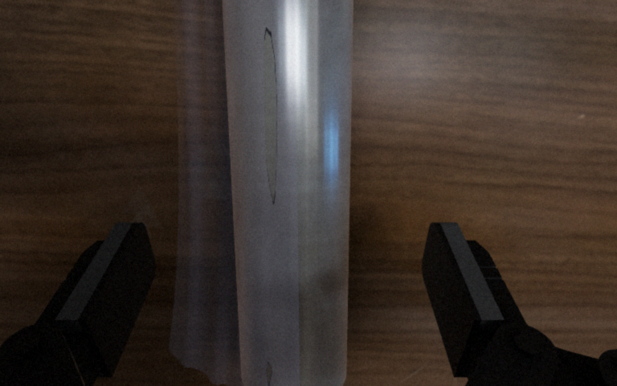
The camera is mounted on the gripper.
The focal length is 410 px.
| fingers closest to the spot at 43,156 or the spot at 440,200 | spot at 440,200 |
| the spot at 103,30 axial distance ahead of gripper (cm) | 7.0 |
